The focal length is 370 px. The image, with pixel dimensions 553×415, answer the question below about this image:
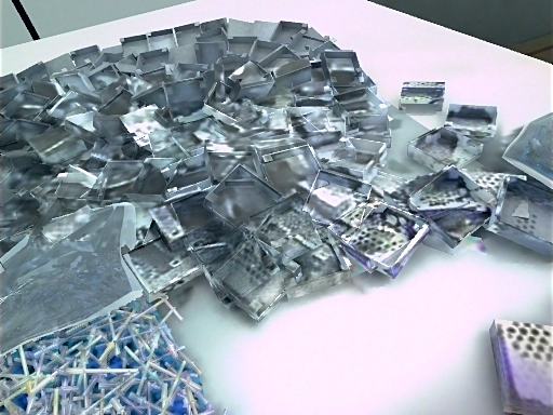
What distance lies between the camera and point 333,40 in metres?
0.47

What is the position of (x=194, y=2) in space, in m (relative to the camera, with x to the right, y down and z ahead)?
(-0.203, -0.508, 0.919)

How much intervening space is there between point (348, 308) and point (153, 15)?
89.9 cm

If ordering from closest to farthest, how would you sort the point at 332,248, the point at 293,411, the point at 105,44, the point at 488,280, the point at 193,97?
1. the point at 293,411
2. the point at 488,280
3. the point at 332,248
4. the point at 193,97
5. the point at 105,44

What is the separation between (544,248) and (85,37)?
92.9cm

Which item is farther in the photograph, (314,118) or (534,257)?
(314,118)

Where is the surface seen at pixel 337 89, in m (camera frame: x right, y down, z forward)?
(0.071, -0.138, 0.432)

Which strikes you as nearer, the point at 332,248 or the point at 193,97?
the point at 332,248

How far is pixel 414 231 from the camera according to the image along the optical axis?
0.24 m

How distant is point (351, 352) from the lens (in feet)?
0.68

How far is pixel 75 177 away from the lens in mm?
356

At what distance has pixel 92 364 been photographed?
202 millimetres

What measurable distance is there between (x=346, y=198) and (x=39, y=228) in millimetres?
227

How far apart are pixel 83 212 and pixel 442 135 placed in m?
0.31

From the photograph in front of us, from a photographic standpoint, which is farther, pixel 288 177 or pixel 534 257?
pixel 288 177

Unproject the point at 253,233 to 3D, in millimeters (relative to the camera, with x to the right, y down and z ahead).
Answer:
(-16, 18, 254)

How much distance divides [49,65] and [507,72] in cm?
63.2

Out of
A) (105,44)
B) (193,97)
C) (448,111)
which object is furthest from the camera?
(105,44)

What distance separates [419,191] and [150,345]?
0.20m

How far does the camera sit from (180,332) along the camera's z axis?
0.759 ft

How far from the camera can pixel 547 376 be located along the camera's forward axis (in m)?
0.17

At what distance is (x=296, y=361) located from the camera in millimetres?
207

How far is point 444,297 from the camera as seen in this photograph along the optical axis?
0.22m
